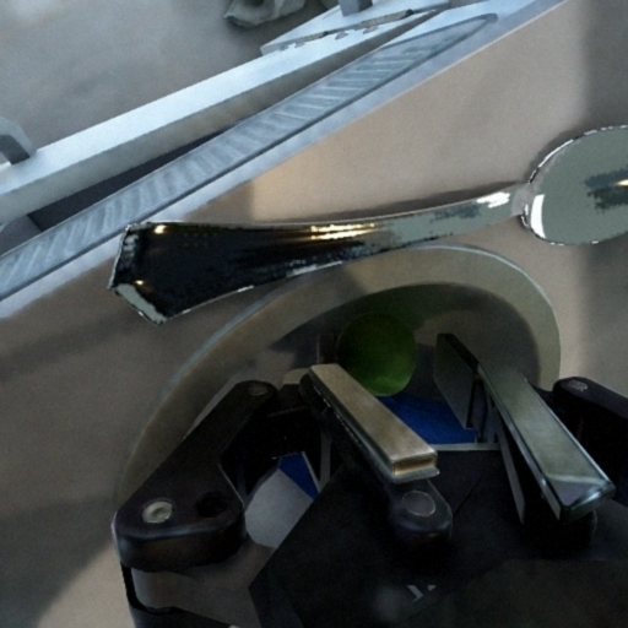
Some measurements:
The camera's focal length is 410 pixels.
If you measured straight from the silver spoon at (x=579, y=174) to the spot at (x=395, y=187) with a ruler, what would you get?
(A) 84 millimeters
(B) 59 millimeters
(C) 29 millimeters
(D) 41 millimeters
(B)
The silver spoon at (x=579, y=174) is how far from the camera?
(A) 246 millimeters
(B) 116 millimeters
(B)
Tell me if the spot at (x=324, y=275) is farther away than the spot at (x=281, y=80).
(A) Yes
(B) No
(B)
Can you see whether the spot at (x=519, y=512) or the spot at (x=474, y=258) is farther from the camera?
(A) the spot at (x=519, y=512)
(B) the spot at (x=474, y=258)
(B)
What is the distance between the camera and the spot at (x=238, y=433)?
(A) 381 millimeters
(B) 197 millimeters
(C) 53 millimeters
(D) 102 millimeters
(D)
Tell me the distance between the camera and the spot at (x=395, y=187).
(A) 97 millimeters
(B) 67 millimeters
(A)
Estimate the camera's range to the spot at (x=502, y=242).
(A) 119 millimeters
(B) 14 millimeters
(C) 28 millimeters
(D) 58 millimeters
(A)
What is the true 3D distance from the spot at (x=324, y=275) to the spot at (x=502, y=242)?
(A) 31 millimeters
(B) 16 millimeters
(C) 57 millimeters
(C)
